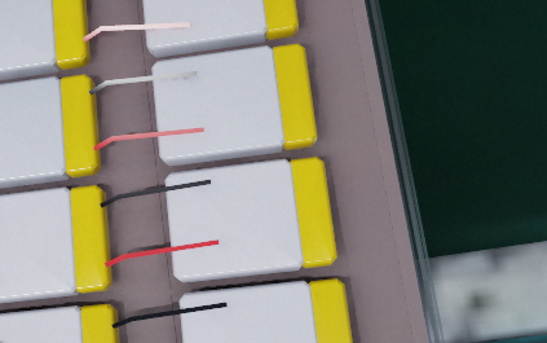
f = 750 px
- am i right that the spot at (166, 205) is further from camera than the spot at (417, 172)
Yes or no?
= no
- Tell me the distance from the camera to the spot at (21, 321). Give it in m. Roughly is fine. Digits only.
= 0.13
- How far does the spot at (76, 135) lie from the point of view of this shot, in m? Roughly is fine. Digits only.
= 0.14
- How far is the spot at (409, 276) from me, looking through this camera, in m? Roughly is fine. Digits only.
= 0.14
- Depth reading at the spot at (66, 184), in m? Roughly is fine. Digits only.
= 0.14
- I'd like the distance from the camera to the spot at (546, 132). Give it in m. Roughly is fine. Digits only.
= 0.41
